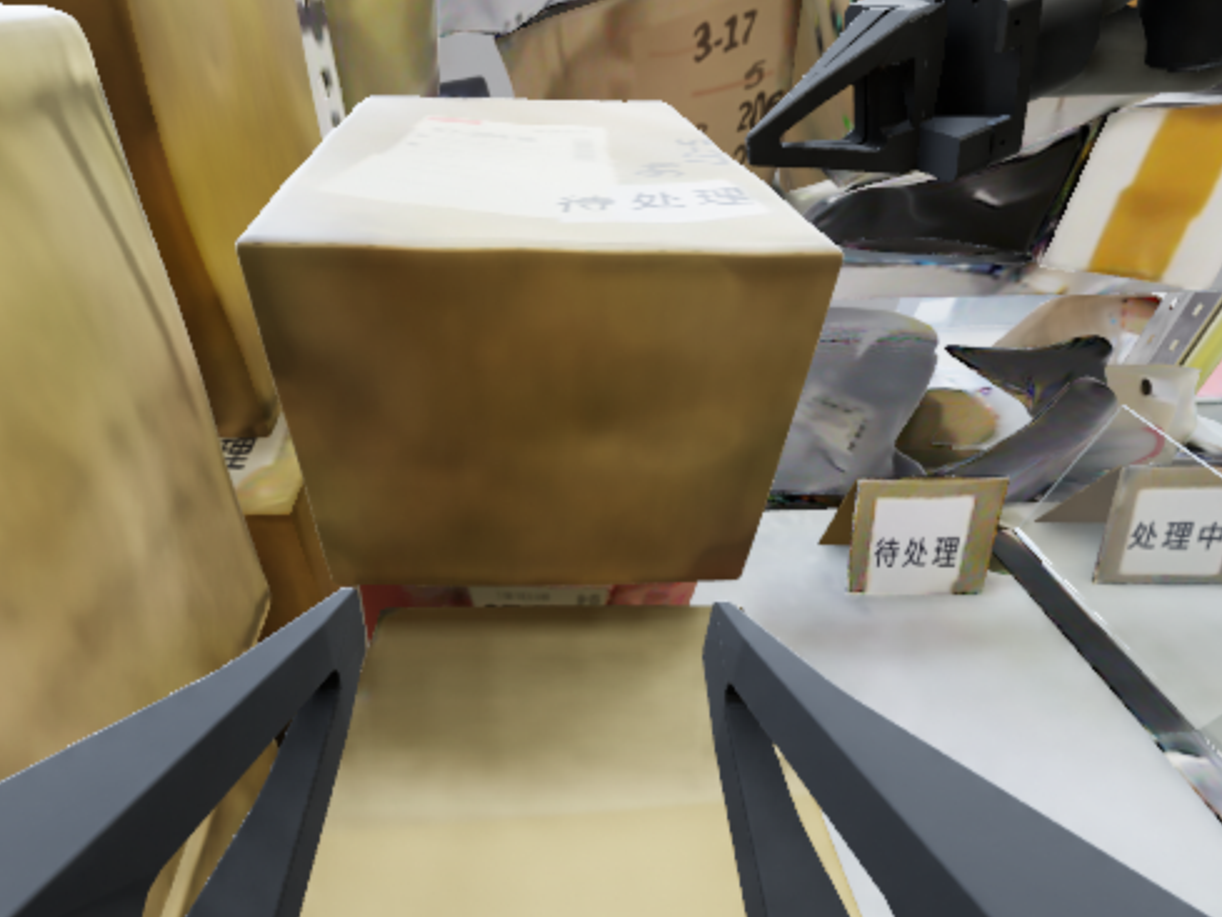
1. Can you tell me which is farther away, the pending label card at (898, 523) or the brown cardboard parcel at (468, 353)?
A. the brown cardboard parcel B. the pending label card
B
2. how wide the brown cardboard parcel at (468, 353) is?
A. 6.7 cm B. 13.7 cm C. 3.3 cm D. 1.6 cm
B
